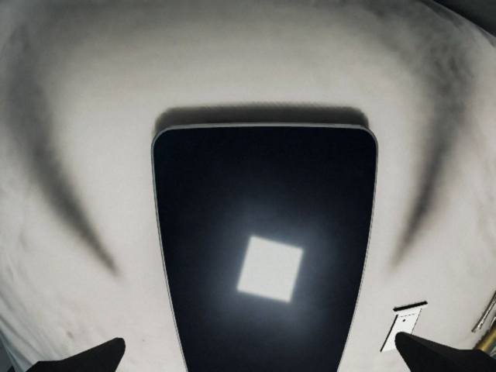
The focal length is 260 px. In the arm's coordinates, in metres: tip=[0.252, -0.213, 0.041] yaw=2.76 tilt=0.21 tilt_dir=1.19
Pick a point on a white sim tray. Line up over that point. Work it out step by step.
White sim tray: pixel (408, 319)
Spot straight below the gripper: (261, 327)
Gap right in the picture: about 0.079 m
Gap up in the picture: about -0.015 m, ignoring height (the point only appears above the landing spot because of the viewpoint)
Picture right, in the arm's axes = (cos(yaw), sin(yaw)) = (cos(2.76), sin(2.76)) = (-0.928, 0.372)
Picture up, in the arm's axes = (-sin(yaw), cos(yaw)) = (-0.372, -0.928)
Move = gap right * picture right + gap up * picture up = 0.079 * (-0.928, 0.372) + (-0.015) * (-0.372, -0.928) = (-0.068, 0.043) m
Goal = tip + move = (0.252, -0.213) + (-0.068, 0.043) = (0.184, -0.170) m
Distance to move = sqrt((-0.068)^2 + 0.043^2) = 0.080 m
Lined up to begin with (within 0.02 m)? 0.080 >= 0.02, so no
